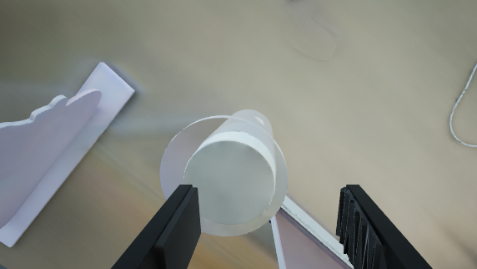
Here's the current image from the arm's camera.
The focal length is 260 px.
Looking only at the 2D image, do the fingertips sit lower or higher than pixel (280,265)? higher
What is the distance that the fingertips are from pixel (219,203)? 7.2 cm
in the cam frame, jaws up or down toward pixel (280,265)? down
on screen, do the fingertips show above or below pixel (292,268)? above
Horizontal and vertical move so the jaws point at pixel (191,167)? left 5.6 cm, up 0.2 cm
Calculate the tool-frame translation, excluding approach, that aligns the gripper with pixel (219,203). left 3.7 cm, down 2.7 cm
